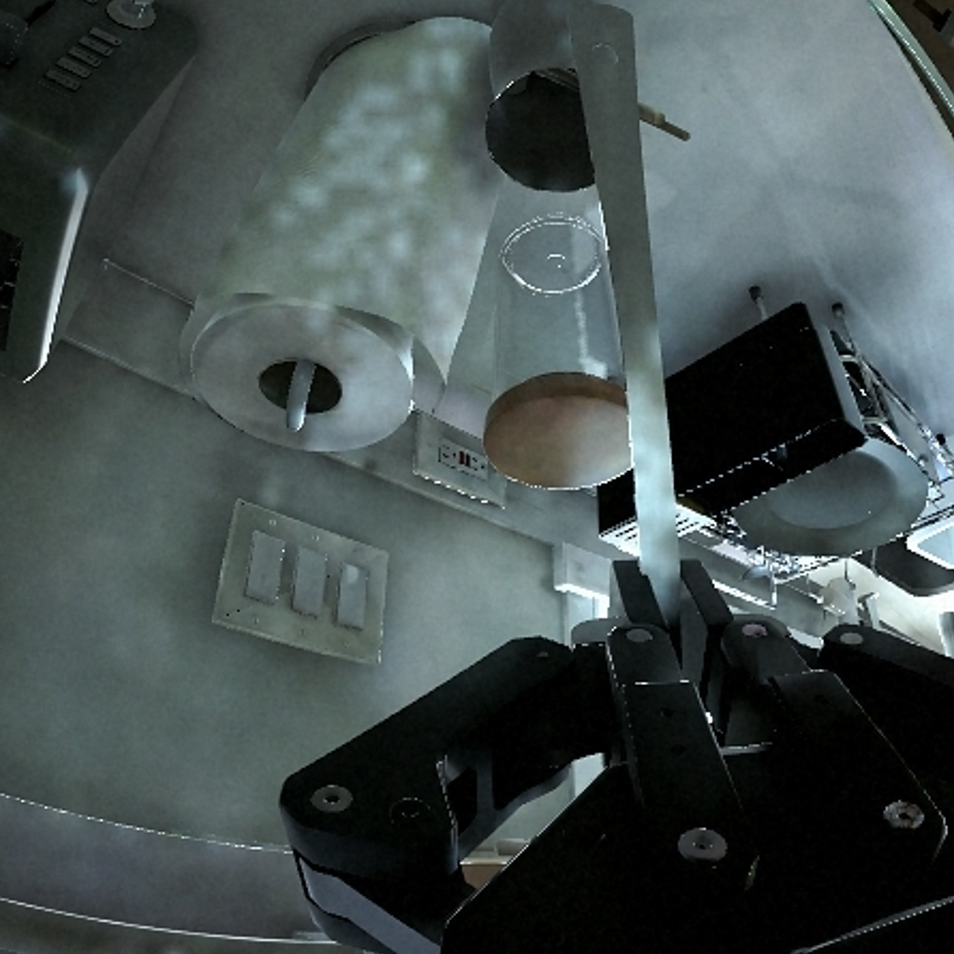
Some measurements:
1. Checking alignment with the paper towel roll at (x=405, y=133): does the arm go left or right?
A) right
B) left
B
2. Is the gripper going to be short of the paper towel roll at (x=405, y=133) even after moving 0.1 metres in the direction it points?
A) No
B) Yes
B
